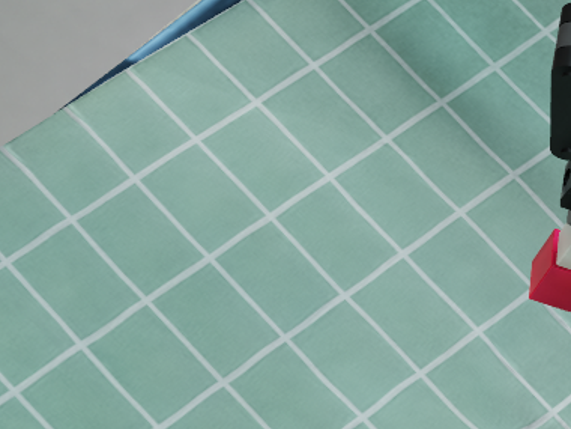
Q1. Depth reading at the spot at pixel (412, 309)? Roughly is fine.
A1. 1.5 m

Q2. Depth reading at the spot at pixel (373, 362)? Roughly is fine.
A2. 1.5 m

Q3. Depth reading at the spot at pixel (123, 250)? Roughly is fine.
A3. 1.5 m

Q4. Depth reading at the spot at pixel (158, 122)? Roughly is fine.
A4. 1.5 m

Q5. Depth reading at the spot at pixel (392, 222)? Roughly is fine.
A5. 1.5 m

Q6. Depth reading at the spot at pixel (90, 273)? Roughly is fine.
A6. 1.4 m

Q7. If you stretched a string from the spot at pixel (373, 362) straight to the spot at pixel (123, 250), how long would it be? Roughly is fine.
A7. 0.1 m

